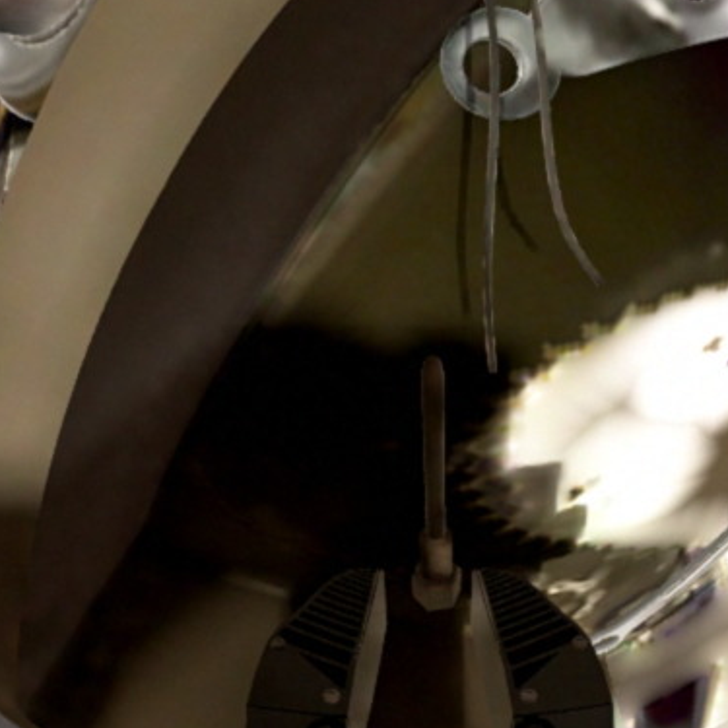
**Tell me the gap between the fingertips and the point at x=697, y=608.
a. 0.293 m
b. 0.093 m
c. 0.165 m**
c.

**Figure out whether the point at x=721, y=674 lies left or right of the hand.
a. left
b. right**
b.

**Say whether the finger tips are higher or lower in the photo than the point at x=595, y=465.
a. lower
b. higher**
a.

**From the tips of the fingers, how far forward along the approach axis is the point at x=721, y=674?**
0.014 m

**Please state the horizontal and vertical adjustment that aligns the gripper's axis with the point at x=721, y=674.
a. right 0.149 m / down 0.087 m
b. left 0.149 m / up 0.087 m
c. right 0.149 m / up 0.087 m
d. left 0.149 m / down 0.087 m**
a.

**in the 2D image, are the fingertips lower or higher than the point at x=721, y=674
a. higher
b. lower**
a.

